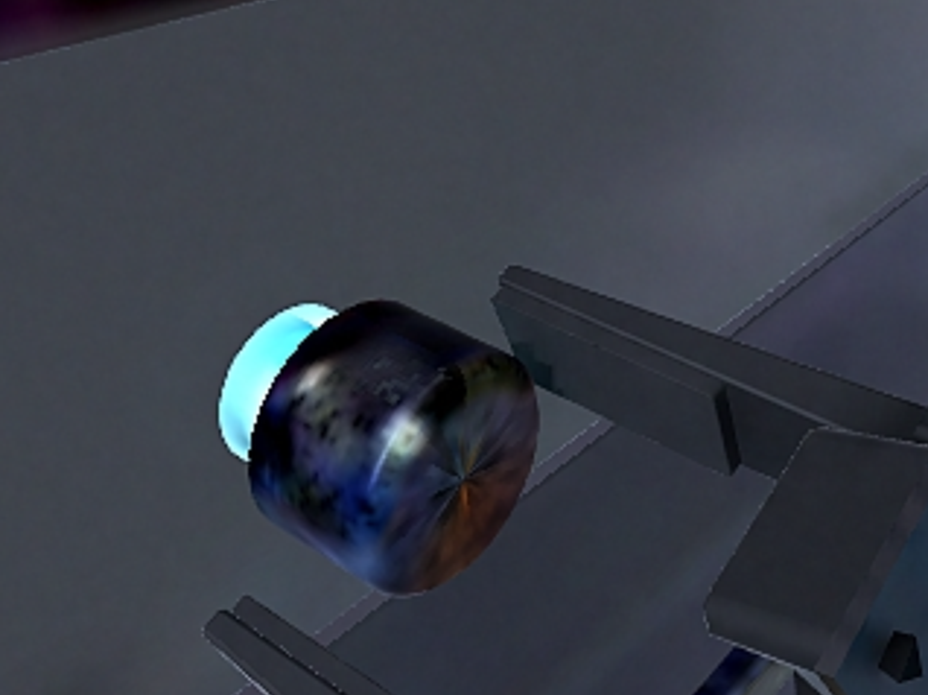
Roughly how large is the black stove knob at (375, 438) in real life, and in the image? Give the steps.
True span ≈ 4.9 cm
Opposite edges: (231, 366), (513, 508)
Apparent span = √((513 - 231)² + (508 - 366)²) = 316 px
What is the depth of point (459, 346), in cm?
18.0
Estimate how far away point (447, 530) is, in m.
0.183
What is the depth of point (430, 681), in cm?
27.0
